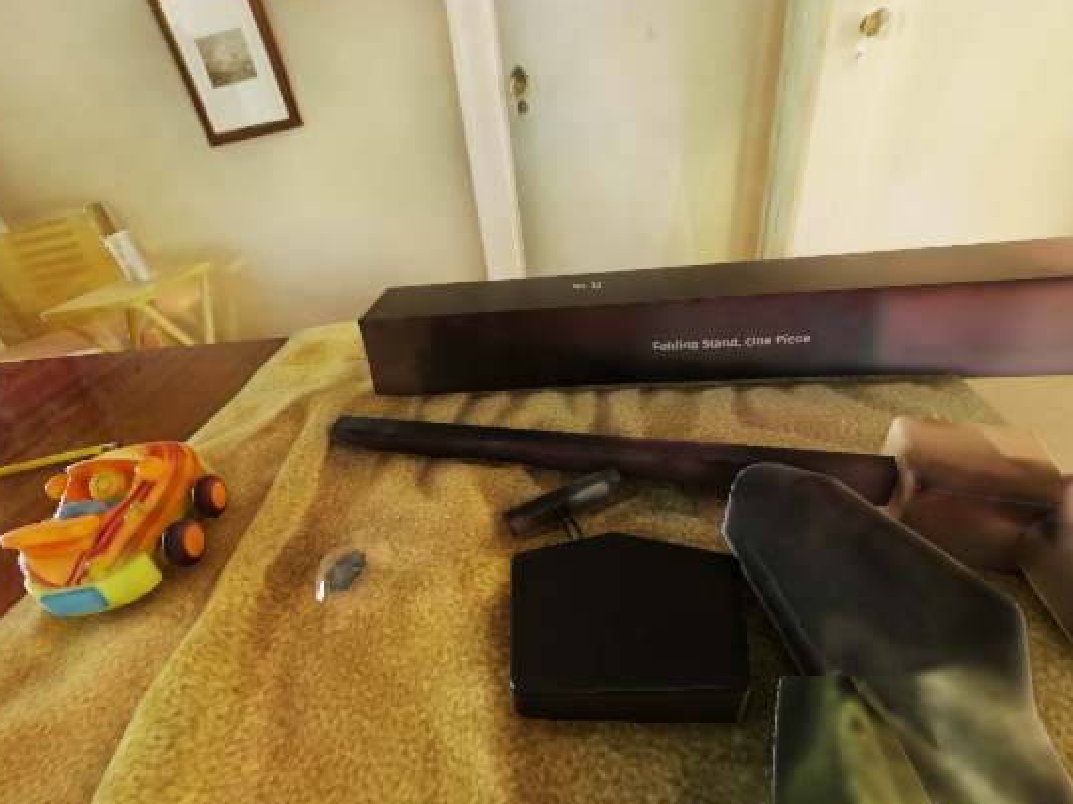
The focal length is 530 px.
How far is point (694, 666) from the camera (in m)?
0.20
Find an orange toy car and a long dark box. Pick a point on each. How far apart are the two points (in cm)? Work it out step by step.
Orange toy car: pixel (111, 562), depth ≈ 29.1 cm
Long dark box: pixel (965, 289), depth ≈ 33.5 cm
Gap across the image ≈ 53.0 cm
Depth gap = 33.5 - 29.1 = 4.4 cm
Distance = √(gap across the image² + depth gap²) = √(53.0² + 4.4²) = 53.2 cm
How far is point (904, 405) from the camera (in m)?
0.34
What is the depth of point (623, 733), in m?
0.20
